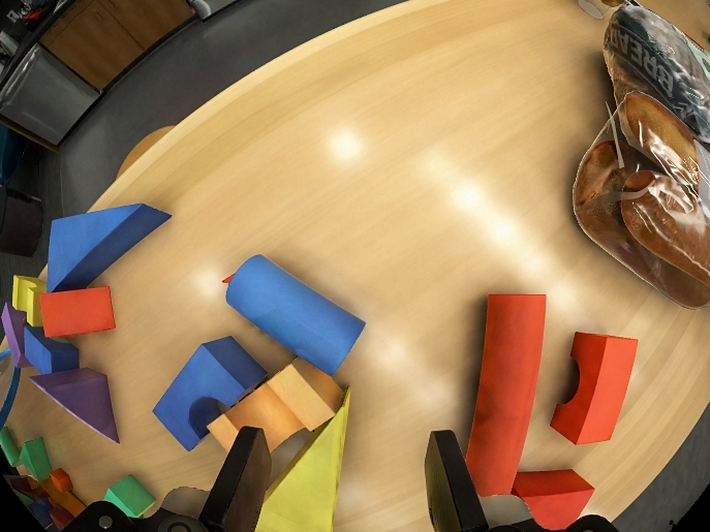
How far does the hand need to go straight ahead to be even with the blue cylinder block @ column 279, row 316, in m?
0.070 m
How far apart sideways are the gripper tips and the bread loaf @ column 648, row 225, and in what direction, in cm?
right 17.4 cm
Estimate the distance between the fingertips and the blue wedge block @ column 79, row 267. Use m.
0.250 m
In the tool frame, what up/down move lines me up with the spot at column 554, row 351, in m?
down 0.028 m
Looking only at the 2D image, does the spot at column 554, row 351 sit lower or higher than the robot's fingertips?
higher
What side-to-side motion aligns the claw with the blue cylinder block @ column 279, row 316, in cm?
left 3.7 cm
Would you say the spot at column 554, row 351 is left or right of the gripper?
right
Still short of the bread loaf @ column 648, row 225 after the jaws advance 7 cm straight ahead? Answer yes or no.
no
